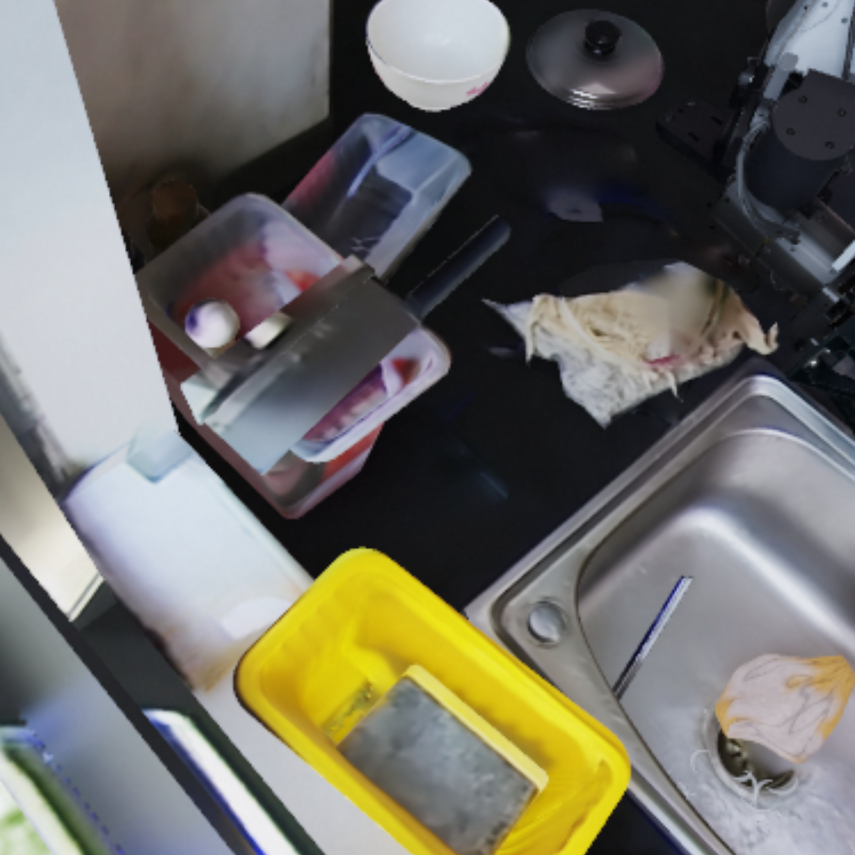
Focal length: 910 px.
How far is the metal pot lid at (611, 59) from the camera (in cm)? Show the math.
Real size ≈ 15.9 cm
Endpoints: (526, 59), (662, 59)
Apparent size = 662 - 526 = 136 px
Distance from the camera = focal length × real size / apparent size = 910 × 15.9 / 136 = 106.4 cm
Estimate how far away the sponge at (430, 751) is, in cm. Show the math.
Real size ≈ 11.0 cm
Endpoints: (375, 704), (516, 825)
Apparent size = √((516 - 375)² + (825 - 704)²) = 186 px
Distance from the camera = focal length × real size / apparent size = 910 × 11.0 / 186 = 53.8 cm
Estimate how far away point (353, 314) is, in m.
0.671
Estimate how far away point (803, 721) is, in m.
0.926
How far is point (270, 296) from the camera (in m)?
0.722
